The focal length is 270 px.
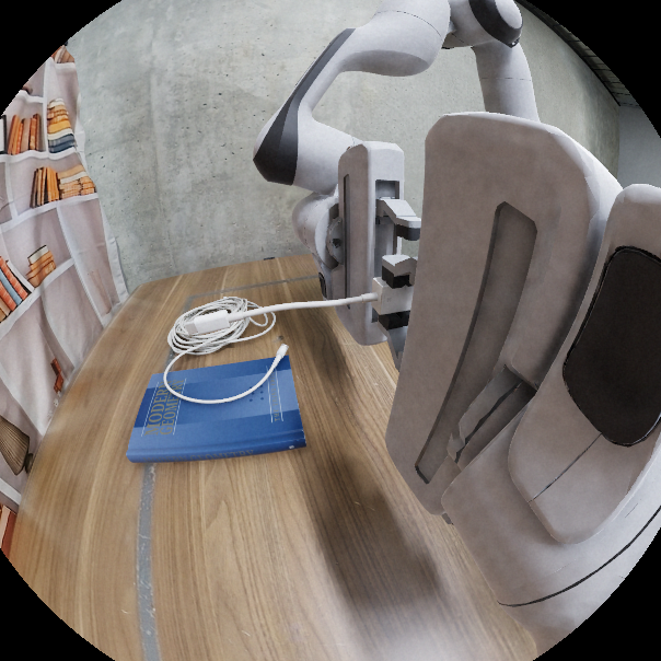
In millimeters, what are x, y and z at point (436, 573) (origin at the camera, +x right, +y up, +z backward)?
(103, -231, -166)

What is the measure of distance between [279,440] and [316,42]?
1069 millimetres

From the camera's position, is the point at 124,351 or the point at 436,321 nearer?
the point at 436,321

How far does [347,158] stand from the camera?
210 millimetres

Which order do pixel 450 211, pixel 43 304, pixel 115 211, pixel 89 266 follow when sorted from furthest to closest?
pixel 115 211 → pixel 89 266 → pixel 43 304 → pixel 450 211

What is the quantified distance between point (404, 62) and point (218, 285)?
68.9 cm

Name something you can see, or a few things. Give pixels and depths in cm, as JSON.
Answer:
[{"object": "white connector", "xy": [382, 296], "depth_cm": 15.7}, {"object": "blue book", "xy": [162, 435], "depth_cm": 27.9}]

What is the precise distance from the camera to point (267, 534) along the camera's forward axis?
20.9 cm

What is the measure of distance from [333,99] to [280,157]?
2.173 feet

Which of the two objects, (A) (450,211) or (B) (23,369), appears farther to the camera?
(B) (23,369)

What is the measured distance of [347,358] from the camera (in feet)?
1.453

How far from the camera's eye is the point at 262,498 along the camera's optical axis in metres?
0.244

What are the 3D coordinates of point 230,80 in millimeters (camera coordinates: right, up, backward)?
(-296, 761, -519)

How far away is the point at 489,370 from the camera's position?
0.265ft

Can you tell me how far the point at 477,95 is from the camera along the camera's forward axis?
68.1cm

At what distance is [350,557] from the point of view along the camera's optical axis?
0.191m

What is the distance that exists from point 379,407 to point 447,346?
274 millimetres

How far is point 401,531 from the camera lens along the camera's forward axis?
0.211 meters
